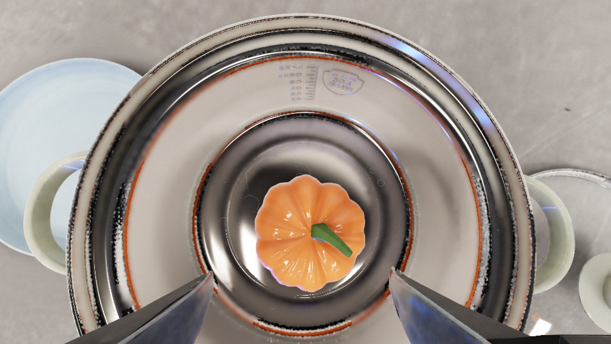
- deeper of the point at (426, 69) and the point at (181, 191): the point at (181, 191)
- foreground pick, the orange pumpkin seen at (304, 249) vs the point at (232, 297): the orange pumpkin seen at (304, 249)
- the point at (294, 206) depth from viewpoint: 0.154 meters
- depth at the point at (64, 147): 0.256 meters
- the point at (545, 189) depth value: 0.143 meters
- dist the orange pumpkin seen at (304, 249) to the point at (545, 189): 0.147 meters
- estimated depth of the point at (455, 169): 0.152 meters
